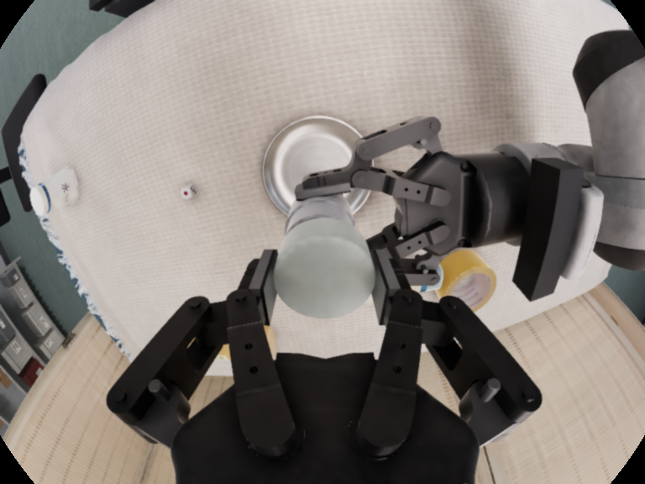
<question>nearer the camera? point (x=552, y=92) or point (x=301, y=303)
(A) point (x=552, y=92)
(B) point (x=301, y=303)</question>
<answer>B</answer>
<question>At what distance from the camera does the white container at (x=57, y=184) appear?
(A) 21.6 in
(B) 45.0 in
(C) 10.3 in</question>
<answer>C</answer>
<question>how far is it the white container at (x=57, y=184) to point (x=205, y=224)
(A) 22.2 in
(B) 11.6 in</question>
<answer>B</answer>
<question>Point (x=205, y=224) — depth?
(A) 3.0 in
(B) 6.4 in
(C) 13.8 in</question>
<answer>C</answer>
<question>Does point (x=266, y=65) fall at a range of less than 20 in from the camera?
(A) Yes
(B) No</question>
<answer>A</answer>
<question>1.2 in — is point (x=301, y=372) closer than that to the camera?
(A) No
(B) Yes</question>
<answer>A</answer>
